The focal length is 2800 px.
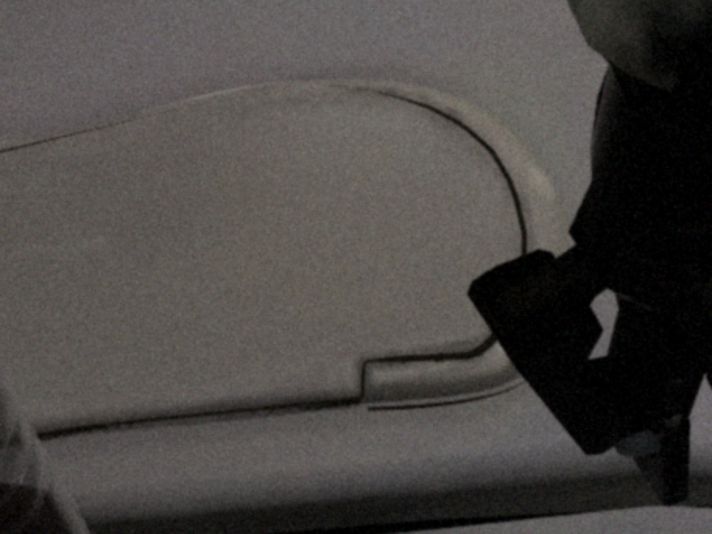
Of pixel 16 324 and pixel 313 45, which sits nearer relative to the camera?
pixel 16 324

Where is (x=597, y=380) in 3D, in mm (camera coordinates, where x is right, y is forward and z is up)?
(61, 706, -29)

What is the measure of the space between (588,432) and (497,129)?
0.21 m

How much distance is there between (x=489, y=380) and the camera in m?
0.83

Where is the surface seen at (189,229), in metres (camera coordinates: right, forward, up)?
(-0.052, 0.870, 0.012)

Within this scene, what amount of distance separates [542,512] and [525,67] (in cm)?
16.2

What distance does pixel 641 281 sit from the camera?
668 mm

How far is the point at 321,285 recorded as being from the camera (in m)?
0.85

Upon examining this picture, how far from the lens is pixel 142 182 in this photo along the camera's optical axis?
88.3cm

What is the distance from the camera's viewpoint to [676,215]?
63.6 cm

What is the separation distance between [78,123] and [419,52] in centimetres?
11.4

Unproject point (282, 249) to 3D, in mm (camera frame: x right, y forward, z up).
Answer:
(-23, 862, 5)

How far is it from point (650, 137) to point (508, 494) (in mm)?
220

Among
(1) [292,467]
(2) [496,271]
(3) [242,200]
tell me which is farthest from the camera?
(3) [242,200]

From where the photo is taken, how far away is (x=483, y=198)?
0.87 m

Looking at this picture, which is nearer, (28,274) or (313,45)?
(28,274)

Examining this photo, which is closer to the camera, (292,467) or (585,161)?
(292,467)

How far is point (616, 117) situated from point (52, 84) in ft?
1.08

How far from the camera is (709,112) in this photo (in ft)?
2.00

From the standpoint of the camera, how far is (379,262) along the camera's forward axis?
85.7 centimetres

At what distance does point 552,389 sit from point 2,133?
29.4 centimetres

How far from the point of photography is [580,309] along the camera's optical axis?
666 millimetres

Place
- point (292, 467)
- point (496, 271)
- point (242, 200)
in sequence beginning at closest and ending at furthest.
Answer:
point (496, 271) → point (292, 467) → point (242, 200)
